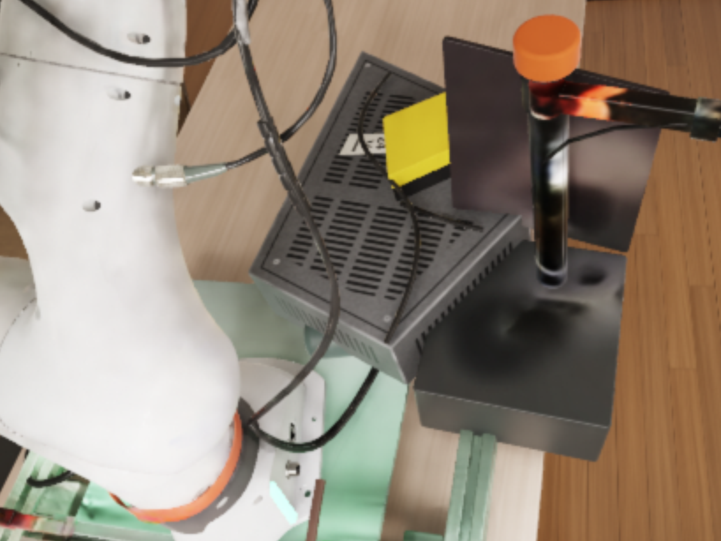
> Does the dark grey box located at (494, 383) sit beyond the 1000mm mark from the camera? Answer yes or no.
No
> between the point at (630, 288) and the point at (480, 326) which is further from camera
The point at (630, 288)
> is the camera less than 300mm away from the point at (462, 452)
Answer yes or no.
No
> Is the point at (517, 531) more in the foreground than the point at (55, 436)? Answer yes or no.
No
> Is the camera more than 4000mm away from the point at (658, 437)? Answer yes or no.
No
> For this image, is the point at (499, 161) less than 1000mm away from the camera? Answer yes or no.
Yes
